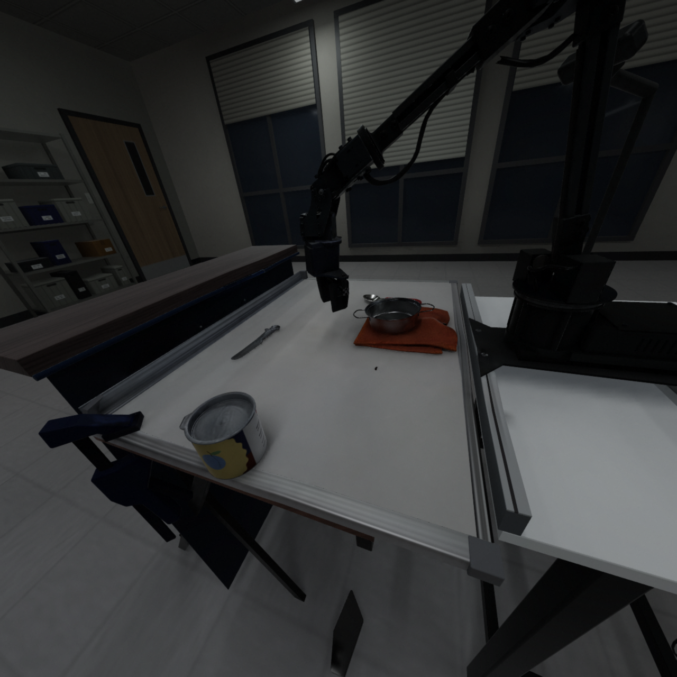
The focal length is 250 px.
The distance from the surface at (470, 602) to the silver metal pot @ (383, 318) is 0.804 m.
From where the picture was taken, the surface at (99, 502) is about 0.983 m away.
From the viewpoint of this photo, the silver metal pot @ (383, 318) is 0.489 m away.
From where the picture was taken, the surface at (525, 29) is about 0.243 m away.
